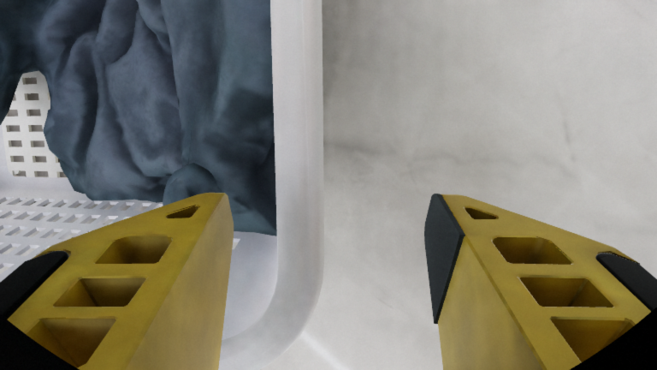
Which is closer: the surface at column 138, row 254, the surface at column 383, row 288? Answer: The surface at column 138, row 254.
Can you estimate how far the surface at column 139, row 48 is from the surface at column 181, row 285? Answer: Around 15.9 centimeters.
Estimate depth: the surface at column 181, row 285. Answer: Around 7.5 centimeters.
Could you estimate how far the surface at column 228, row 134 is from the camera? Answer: Around 16.3 centimeters.
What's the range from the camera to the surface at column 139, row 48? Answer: Around 20.3 centimeters.
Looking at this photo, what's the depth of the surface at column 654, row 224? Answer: Around 20.1 centimeters.
